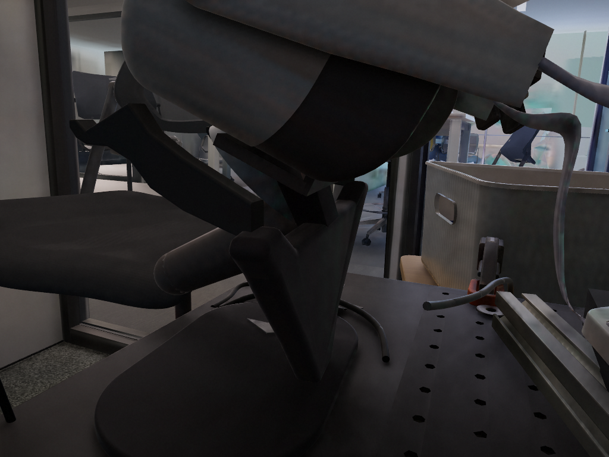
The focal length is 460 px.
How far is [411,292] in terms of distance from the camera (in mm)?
402

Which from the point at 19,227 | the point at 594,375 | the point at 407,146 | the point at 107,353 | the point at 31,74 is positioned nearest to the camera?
the point at 594,375

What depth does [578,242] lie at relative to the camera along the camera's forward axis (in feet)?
1.448

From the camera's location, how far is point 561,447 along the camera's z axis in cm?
18.8

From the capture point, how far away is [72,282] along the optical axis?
0.471 meters

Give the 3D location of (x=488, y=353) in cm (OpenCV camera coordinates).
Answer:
(10.6, 7.2, 26.7)

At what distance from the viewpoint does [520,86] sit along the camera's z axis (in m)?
0.115

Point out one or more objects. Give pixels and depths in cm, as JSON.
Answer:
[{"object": "headset", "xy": [315, 112], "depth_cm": 14.7}, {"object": "black stand", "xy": [260, 400], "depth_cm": 22.1}]

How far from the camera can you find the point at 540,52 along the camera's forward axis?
0.113 meters

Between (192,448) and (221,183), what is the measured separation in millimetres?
108

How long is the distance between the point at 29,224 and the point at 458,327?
0.608 metres

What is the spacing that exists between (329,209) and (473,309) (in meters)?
0.166

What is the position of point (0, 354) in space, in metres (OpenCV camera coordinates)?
(-1.107, 0.459, 1.683)

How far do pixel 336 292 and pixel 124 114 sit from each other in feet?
0.456

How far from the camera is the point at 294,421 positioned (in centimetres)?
20.6

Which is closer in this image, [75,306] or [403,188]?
[403,188]

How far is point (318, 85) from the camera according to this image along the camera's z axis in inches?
5.69

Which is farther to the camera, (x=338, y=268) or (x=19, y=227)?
(x=19, y=227)
